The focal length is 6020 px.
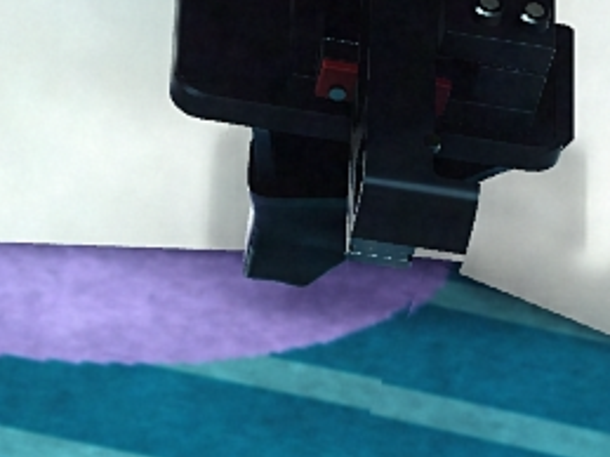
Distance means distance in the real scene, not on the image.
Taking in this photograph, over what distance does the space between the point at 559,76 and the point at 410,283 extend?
9.3 centimetres

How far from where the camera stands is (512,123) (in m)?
0.91

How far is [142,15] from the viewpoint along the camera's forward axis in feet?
3.47

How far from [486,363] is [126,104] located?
0.09 m

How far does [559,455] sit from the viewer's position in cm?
98.0

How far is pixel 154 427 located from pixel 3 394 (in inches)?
1.02

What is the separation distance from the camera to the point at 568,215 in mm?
1024

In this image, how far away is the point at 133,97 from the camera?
3.425 feet

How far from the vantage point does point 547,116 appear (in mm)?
916

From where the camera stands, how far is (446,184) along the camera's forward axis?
34.22 inches

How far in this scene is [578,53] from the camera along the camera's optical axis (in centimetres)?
105.2

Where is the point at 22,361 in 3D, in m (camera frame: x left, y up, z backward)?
(0.047, -0.022, -0.994)

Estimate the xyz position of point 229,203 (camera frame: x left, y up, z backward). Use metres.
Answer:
(0.013, 0.004, -1.026)

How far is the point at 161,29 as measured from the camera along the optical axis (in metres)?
1.06

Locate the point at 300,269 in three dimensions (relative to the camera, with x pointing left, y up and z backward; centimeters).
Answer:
(0.1, -0.7, -97.7)
